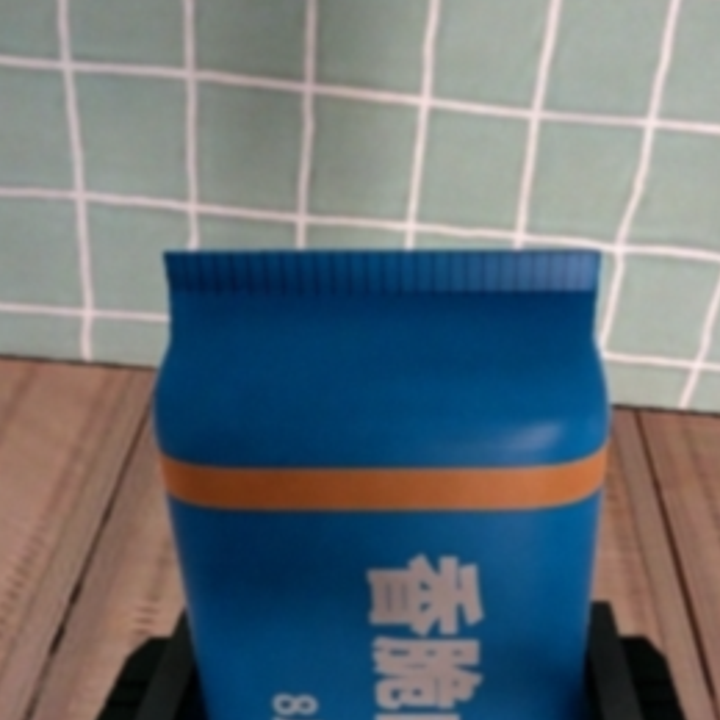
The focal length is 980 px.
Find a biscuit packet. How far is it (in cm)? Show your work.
Position in the image: (397, 519)
Opposite edges: (168, 522), (598, 522)
Span in the image = 598 - 168 = 430 px
Physical span ≈ 5.0 cm
Distance = focal length · physical span / span in the image = 980 · 5.0 / 430 = 11.4 cm
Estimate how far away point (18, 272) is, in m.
0.359
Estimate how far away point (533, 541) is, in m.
0.113
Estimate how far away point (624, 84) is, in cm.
32.9
